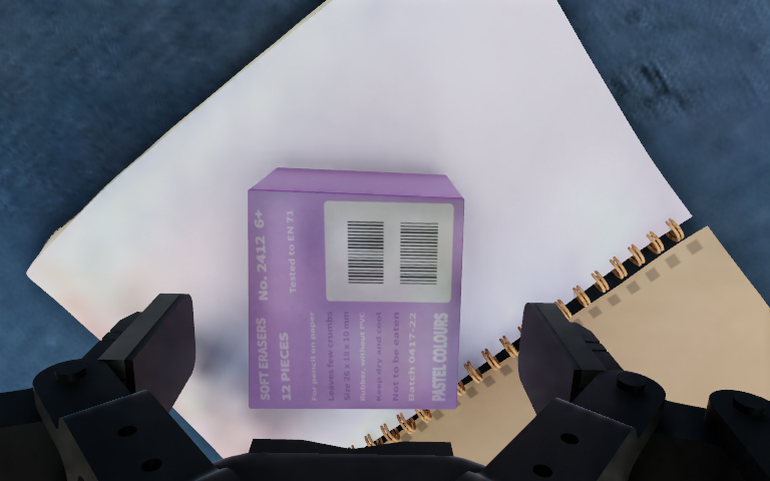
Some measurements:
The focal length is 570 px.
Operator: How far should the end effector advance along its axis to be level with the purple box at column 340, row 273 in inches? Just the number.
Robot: 0.5
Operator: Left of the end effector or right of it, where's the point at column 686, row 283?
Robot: right
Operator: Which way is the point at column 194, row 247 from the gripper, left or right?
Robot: left
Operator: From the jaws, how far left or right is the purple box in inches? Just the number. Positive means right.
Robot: -0.2
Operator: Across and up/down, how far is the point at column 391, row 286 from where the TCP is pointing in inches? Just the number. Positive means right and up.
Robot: 0.4, 0.2
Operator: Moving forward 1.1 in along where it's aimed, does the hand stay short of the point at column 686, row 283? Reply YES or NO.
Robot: YES
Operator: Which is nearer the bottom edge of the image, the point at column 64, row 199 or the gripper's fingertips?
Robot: the gripper's fingertips
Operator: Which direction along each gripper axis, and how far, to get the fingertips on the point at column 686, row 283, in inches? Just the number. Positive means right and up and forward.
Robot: 4.8, -0.4, 2.2
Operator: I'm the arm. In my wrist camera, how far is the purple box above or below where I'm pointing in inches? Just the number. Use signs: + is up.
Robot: 0.4
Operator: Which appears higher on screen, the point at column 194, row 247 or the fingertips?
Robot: the point at column 194, row 247
